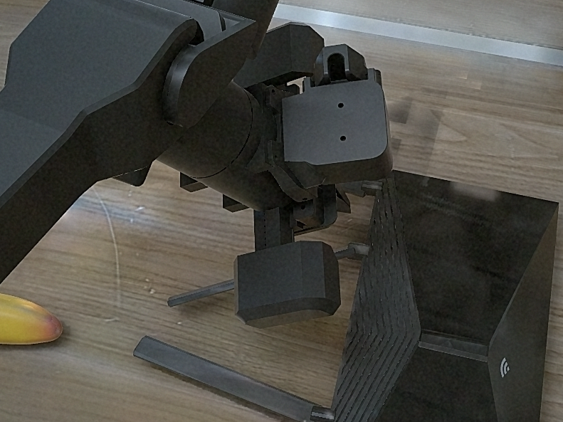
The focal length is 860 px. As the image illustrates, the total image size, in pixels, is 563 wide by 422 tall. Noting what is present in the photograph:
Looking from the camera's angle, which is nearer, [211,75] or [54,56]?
[54,56]

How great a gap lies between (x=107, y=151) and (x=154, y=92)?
31 millimetres

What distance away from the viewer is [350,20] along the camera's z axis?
75.4 centimetres

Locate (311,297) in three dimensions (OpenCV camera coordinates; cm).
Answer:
(1.7, 4.8, 47.8)

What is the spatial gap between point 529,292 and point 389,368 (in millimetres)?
112

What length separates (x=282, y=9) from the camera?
766mm

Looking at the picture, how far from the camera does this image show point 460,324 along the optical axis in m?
0.56

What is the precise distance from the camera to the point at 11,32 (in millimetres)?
775

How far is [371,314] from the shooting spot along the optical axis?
0.57m

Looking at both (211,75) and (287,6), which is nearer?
(211,75)

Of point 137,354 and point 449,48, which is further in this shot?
point 449,48

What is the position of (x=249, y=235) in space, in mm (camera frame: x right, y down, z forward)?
(-24, 19, 650)

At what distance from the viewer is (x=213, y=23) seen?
1.328ft

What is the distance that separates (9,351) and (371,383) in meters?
0.26

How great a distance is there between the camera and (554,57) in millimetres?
717

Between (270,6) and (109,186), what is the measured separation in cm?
28.2

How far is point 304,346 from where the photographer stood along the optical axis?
601 mm
